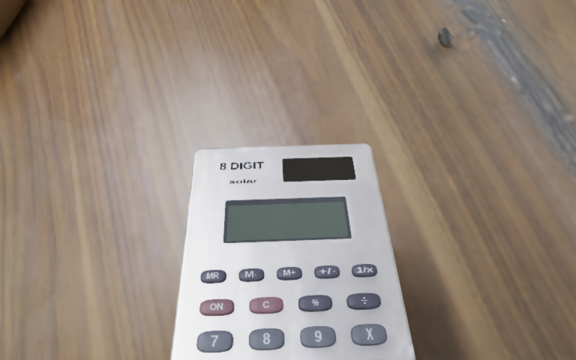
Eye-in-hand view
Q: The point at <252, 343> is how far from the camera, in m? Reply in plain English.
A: From the lens, the point at <252, 343> is about 0.084m away.
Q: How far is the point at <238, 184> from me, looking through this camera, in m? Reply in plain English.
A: The camera sees the point at <238, 184> at a depth of 0.109m.
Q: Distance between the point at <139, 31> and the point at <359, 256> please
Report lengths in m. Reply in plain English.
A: As the crow flies, the point at <139, 31> to the point at <359, 256> is 0.230m.
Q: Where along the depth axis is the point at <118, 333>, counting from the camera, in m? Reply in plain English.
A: Along the camera's viewing axis, the point at <118, 333> is 0.190m out.
